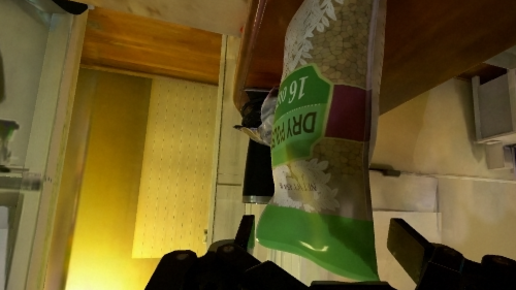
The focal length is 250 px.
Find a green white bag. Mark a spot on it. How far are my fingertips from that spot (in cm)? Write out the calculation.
Where the fingertips would meet: at (319, 221), depth ≈ 17.1 cm
Green white bag: at (319, 123), depth ≈ 14.5 cm
Ahead = object depth - fingertip depth = 14.5 - 17.1 = -2.6 cm
Right of the fingertips ≈ -0.3 cm
Down from the fingertips ≈ -6.2 cm
Total distance = √(ahead² + right² + down²) = √((-2.6)² + (-0.3)² + (-6.2)²) = 6.7 cm
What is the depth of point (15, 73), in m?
1.339
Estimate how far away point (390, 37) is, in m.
0.257
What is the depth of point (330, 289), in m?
0.093
